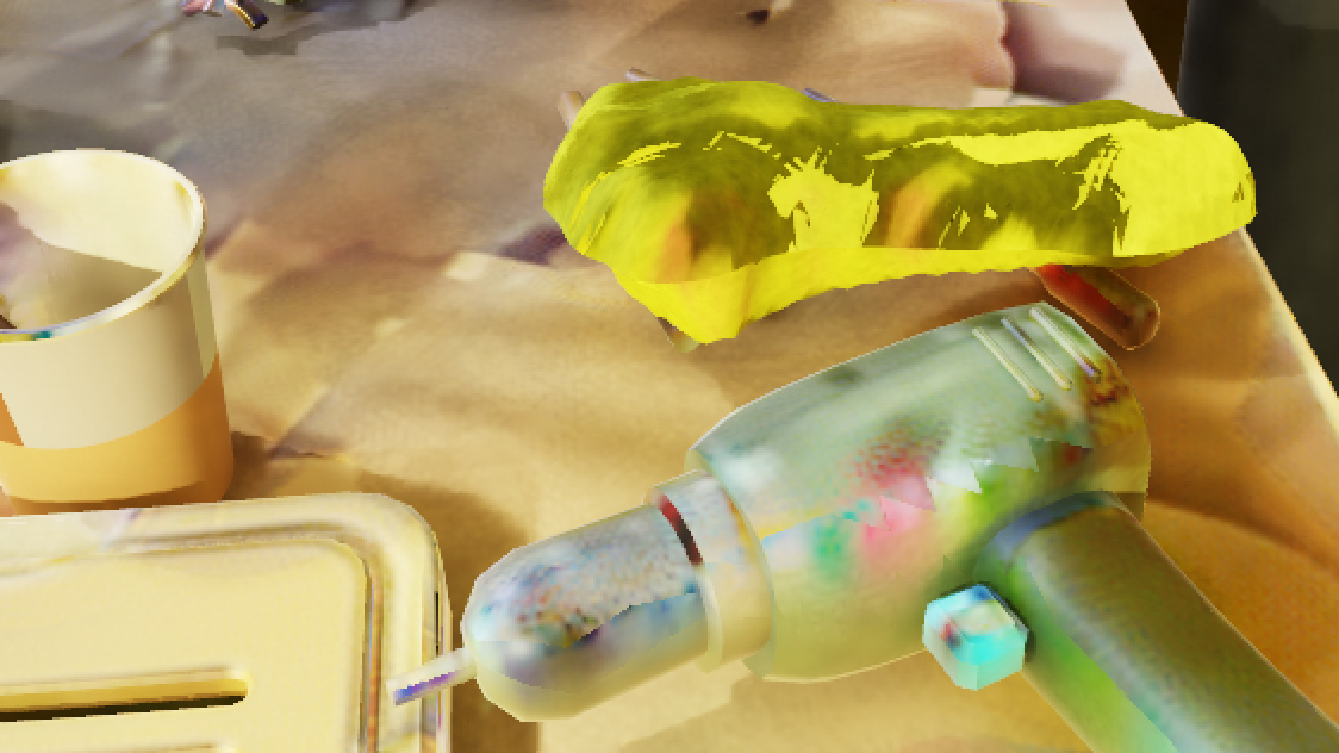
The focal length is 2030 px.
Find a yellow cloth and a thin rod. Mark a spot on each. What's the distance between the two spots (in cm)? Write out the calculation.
Yellow cloth: at (732, 206), depth ≈ 53.5 cm
Thin rod: at (1068, 282), depth ≈ 58.2 cm
Difference across the image ≈ 9.8 cm
Depth difference = 58.2 - 53.5 = 4.7 cm
Total distance = √(difference across the image² + depth difference²) = √(9.8² + 4.7²) = 10.9 cm
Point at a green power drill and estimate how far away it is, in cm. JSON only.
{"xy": [994, 456], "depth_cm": 45.7}
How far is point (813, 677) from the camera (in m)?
0.47
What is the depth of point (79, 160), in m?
0.52
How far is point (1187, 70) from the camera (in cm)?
94.5
